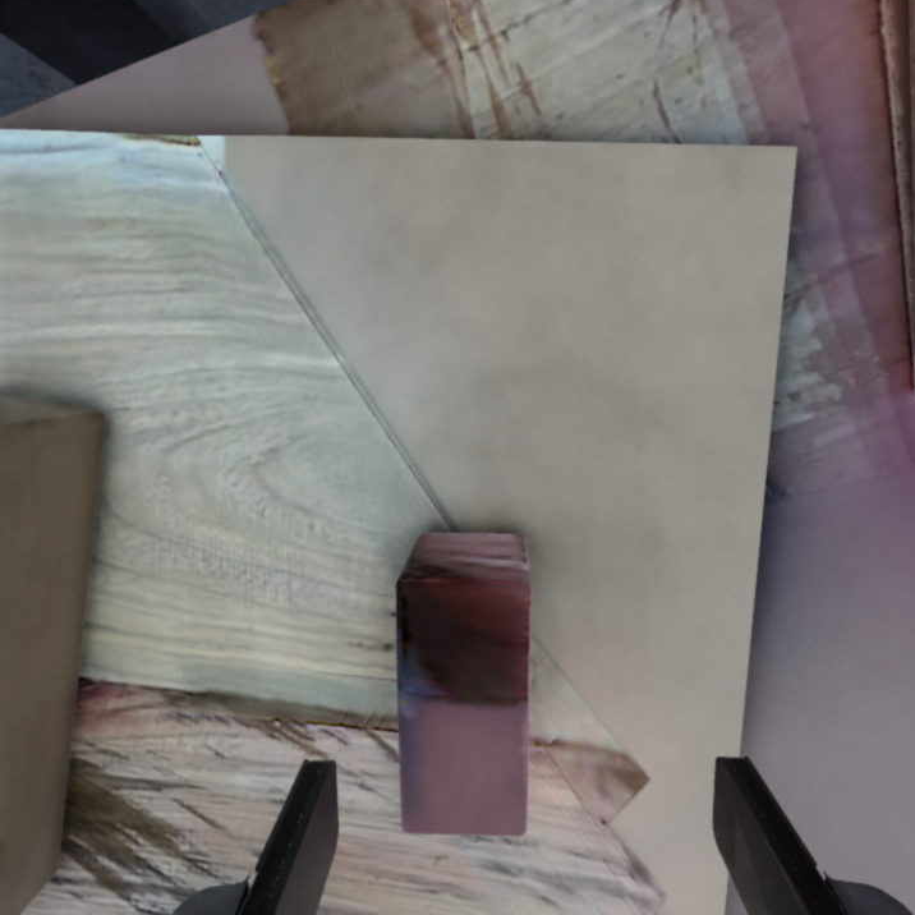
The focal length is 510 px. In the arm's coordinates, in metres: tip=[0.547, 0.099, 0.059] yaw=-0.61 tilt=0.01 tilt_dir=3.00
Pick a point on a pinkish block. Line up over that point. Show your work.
Pinkish block: pixel (442, 624)
Going straight down, the gripper lands at: (515, 658)
Error right in the picture ≈ -0.024 m
Error up in the picture ≈ 0.012 m
Picture right, in the arm's axes = (cos(yaw), sin(yaw)) = (cos(-0.61), sin(-0.61)) = (0.820, -0.573)
Picture up, in the arm's axes = (-sin(yaw), cos(yaw)) = (0.573, 0.820)
Move = error right × picture right + error up × picture up = -0.024 × (0.820, -0.573) + 0.012 × (0.573, 0.820) = (-0.013, 0.024) m
Goal = tip + move = (0.547, 0.099) + (-0.013, 0.024) = (0.534, 0.123) m
Distance to move = √((-0.013)² + 0.024²) = 0.027 m
Lined up before moving (within 0.02 m)? 0.027 ≥ 0.02, so no
